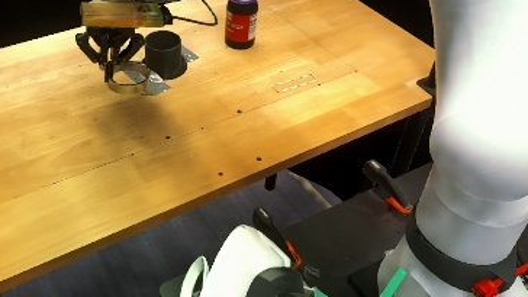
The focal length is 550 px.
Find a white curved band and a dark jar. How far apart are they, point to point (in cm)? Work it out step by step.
White curved band: at (198, 264), depth ≈ 80.5 cm
Dark jar: at (235, 13), depth ≈ 120.4 cm
Offset across the image ≈ 43.0 cm
Depth offset = 120.4 − 80.5 = 39.9 cm
Straight-line distance = √(offset across the image² + depth offset²) = √(43.0² + 39.9²) = 58.7 cm
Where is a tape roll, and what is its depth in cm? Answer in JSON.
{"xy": [139, 89], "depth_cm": 104.1}
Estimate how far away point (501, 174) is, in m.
0.466
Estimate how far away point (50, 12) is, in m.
1.538
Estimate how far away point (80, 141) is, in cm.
103.1
